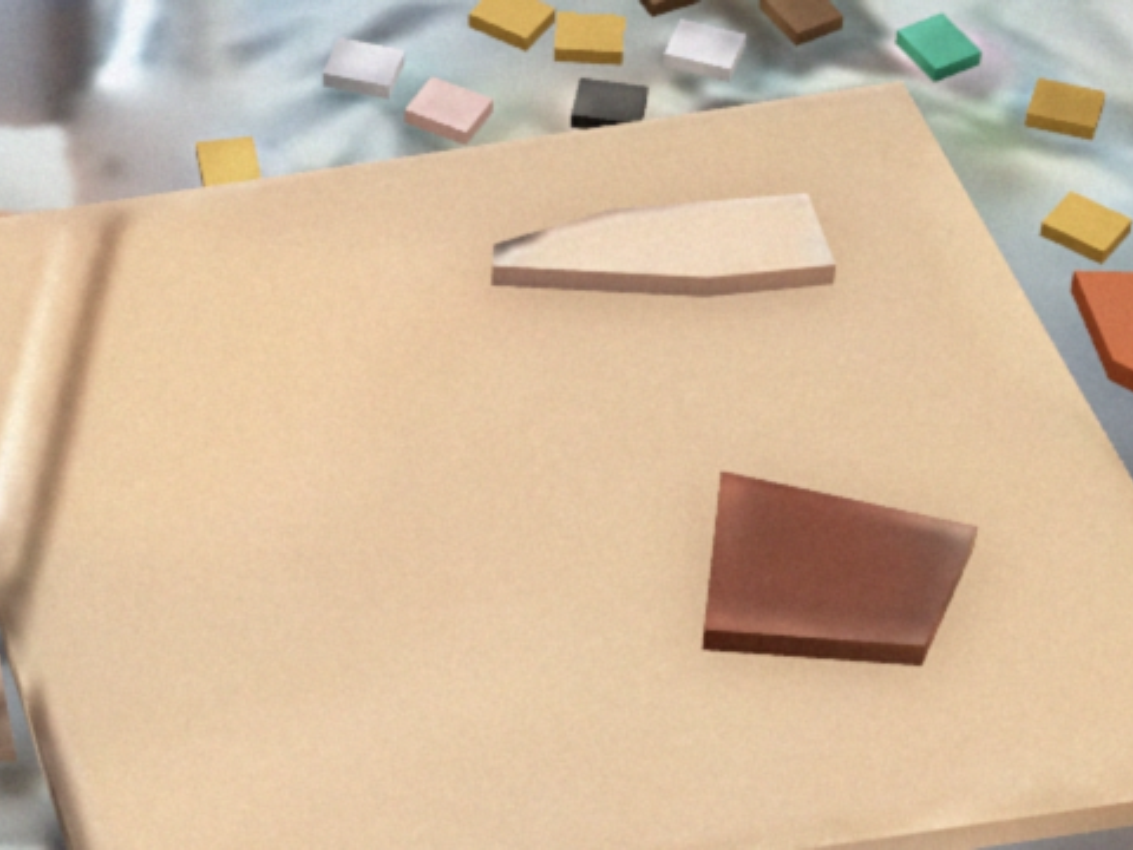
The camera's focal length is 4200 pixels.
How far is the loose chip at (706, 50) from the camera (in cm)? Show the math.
True span ≈ 1.1 cm
Edge pixels: (670, 42), (740, 59)
Span in the image = √((740 - 670)² + (59 - 42)²) = 72 px
Depth = focal length · true span / span in the image = 4200 · 1.1 / 72 = 64.2 cm
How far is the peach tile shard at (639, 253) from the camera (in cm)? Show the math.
True span ≈ 4.9 cm
Edge pixels: (493, 265), (826, 239)
Span in the image = √((826 - 493)² + (265 - 239)²) = 334 px
Depth = focal length · true span / span in the image = 4200 · 4.9 / 334 = 61.6 cm
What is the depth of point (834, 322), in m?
0.611
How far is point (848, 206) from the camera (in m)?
0.628
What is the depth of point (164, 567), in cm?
57.5
